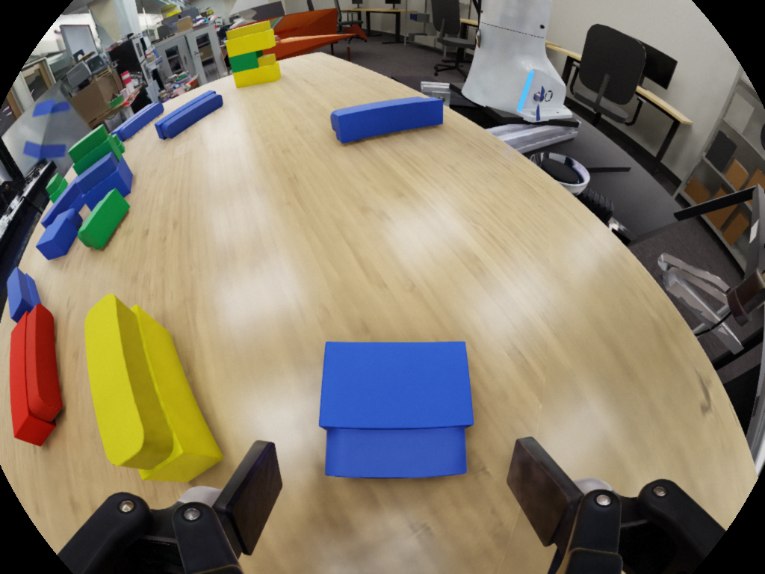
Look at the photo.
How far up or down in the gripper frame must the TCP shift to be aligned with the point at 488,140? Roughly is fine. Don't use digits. Twenty-two centimetres up.
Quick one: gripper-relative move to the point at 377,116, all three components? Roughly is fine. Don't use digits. One centimetre left, twenty-three centimetres up and eighteen centimetres forward.
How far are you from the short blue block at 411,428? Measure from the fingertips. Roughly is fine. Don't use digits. One centimetre.
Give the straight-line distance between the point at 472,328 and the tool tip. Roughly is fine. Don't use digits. Nine centimetres.
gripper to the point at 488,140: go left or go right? Right.
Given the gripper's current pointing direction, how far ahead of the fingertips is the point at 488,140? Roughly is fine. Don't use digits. Twenty centimetres.
